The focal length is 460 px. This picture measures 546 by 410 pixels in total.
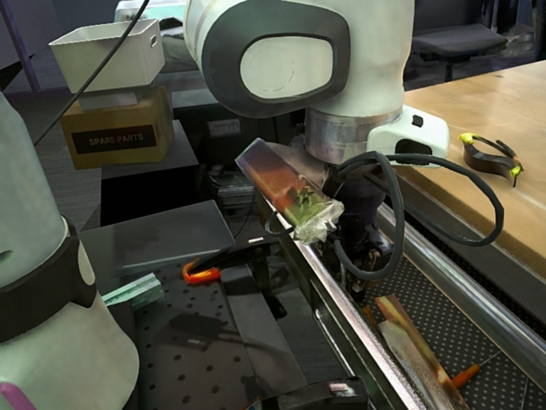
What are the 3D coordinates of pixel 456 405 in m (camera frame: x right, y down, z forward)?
(0.151, 0.165, 0.381)

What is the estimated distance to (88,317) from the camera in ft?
1.08

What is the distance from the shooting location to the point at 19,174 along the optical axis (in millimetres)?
269

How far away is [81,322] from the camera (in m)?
0.32

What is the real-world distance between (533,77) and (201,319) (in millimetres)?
636

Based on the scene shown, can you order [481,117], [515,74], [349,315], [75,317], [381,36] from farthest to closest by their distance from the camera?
[515,74]
[481,117]
[349,315]
[381,36]
[75,317]

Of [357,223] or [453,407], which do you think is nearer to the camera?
[453,407]

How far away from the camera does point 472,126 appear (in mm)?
594

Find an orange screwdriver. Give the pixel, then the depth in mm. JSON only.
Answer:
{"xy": [456, 380], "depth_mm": 407}

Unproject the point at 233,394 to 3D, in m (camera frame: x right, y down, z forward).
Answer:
(-0.033, 0.157, 0.382)

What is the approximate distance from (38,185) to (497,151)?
0.47m

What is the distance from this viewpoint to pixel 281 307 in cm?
57.5

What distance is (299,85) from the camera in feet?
1.10

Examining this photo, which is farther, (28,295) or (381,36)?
(381,36)

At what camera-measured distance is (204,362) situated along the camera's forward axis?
415mm

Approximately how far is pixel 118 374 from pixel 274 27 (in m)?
0.28

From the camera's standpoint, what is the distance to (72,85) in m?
1.35

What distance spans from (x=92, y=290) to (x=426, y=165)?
0.936 ft
